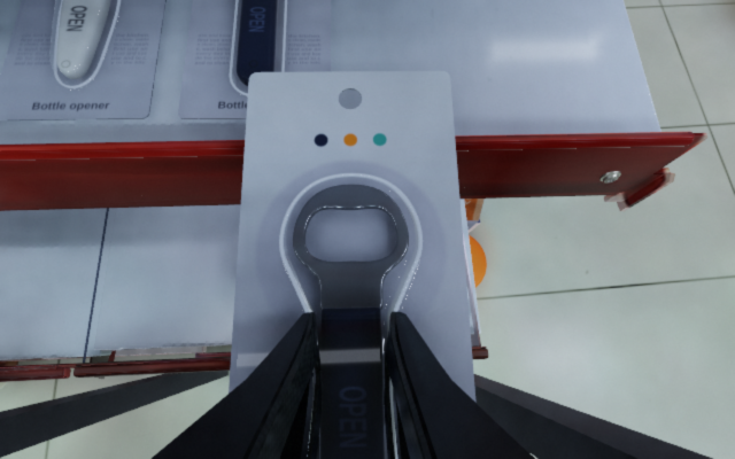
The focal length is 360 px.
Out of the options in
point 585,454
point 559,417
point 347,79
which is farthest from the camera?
point 559,417

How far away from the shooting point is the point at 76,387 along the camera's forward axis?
110.7cm

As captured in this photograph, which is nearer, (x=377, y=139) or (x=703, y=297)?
(x=377, y=139)

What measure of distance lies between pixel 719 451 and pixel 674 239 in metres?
0.683

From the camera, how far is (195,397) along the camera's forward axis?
1.111m

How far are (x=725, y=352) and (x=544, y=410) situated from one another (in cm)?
134.7

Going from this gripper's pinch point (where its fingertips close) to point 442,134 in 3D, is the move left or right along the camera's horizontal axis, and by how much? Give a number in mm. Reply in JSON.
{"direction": "right", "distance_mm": 31}

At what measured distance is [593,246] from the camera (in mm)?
1286

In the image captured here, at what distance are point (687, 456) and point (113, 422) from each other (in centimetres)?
137.0

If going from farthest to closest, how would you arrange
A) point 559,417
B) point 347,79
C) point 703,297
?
point 703,297 → point 559,417 → point 347,79

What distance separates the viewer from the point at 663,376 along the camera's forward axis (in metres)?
1.172

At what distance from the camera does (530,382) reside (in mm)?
1154

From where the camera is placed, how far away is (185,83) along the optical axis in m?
0.174

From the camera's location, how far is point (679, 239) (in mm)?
1304

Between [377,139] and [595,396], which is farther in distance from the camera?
[595,396]

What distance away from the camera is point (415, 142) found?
0.123 metres

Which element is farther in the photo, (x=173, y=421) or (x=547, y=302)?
(x=547, y=302)

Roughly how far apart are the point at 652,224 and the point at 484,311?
0.726m

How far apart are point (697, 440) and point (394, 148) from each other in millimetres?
1591

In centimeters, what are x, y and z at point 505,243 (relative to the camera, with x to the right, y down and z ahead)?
(49.3, 5.1, 127.8)

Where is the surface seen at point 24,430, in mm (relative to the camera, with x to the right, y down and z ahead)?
(-416, 244, 435)

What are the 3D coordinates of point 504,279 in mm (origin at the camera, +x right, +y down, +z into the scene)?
(476, 173, 1243)

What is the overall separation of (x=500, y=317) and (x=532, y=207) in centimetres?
42.6

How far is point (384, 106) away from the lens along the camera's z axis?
12.6cm

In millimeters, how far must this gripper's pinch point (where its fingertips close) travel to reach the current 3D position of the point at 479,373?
1198

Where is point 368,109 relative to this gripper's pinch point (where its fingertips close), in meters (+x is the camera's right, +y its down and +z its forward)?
(0.005, -0.071, 0.023)

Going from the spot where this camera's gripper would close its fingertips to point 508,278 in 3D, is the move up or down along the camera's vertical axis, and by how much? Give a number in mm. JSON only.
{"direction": "down", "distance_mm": 140}
